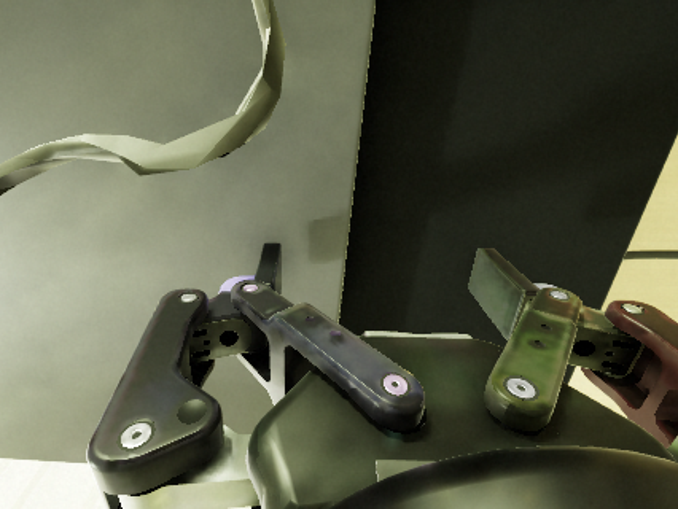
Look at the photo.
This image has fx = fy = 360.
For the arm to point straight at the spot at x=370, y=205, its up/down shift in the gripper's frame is 2 centimetres up.
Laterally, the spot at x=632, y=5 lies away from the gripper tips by 10 centimetres to the right.
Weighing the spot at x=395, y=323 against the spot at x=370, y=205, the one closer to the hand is the spot at x=370, y=205.
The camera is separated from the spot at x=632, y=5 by 14 centimetres.
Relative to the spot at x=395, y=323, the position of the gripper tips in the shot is higher.
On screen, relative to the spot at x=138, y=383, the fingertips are higher.
